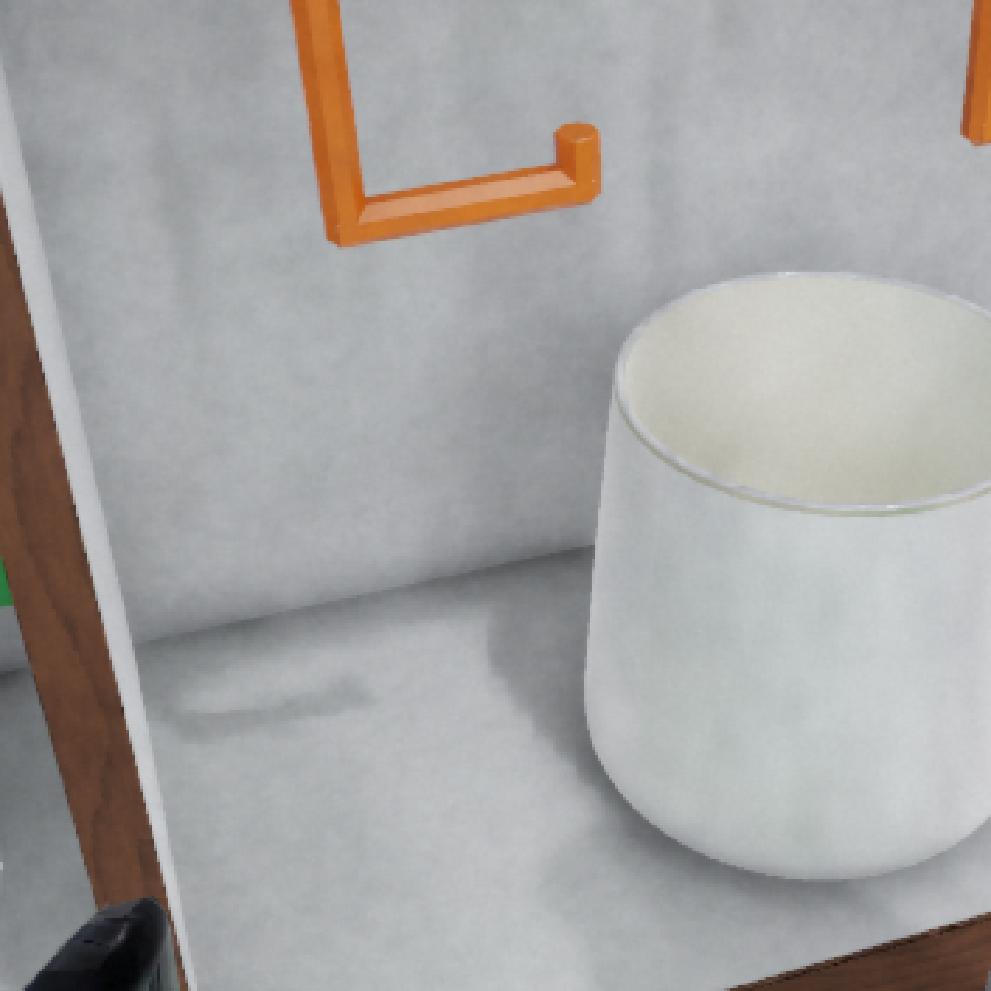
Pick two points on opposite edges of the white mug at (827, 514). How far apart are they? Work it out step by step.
Physical size ≈ 12.3 cm
Endpoints: (767, 875), (867, 275)
Apparent size = √((867 − 767)² + (875 − 275)²) = 608 px
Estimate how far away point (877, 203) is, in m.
0.388
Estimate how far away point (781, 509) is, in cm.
28.4
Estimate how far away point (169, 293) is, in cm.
34.3
